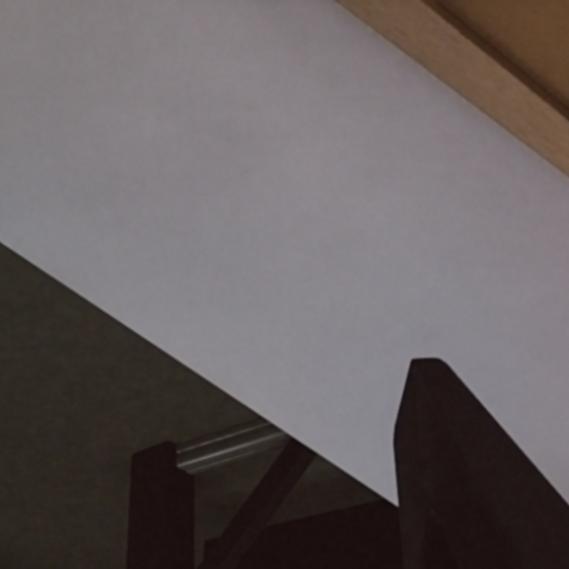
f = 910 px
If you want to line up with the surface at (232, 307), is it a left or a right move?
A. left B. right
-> B.
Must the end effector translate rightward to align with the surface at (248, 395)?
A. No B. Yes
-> B.
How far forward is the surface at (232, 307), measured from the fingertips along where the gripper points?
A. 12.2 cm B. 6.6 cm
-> A.
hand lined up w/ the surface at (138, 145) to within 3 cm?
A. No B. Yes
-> A.
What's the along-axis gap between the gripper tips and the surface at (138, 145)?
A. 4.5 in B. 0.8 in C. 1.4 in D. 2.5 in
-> A.
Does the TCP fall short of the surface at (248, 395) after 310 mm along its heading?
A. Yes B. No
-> B.
